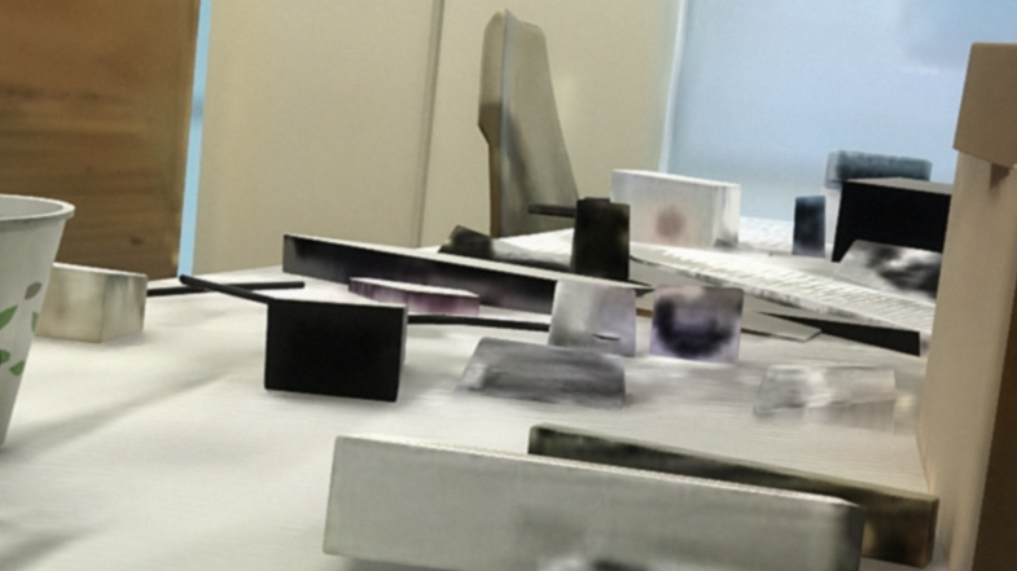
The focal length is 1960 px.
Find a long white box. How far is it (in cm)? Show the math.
Pixel: (482, 499)
Endpoints: (329, 490), (859, 559)
Size in pixels = sqrt((859 - 329)^2 + (559 - 490)^2) = 534 px
True size: about 15.4 cm
Distance = focal length * true size / size in pixels = 1960 * 15.4 / 534 = 56.5 cm
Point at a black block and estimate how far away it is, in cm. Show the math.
Pixel: (328, 361)
Endpoints: (265, 344), (405, 353)
Size in pixels = sqrt((405 - 265)^2 + (353 - 344)^2) = 140 px
True size: about 6.6 cm
Distance = focal length * true size / size in pixels = 1960 * 6.6 / 140 = 92.4 cm
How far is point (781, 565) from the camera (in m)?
0.56
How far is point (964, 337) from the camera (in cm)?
72.4
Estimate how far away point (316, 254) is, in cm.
148.4
